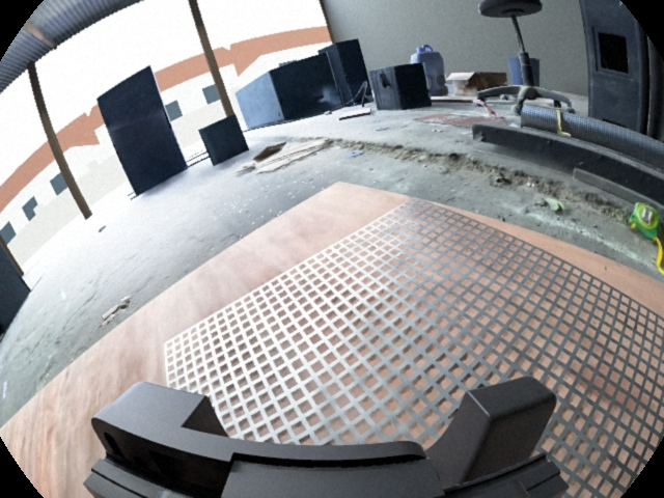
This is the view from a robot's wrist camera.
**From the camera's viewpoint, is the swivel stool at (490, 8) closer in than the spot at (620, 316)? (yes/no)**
No.

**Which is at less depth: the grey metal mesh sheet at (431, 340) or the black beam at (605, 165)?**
The grey metal mesh sheet.

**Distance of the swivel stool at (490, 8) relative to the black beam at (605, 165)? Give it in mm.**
Approx. 1043 millimeters.

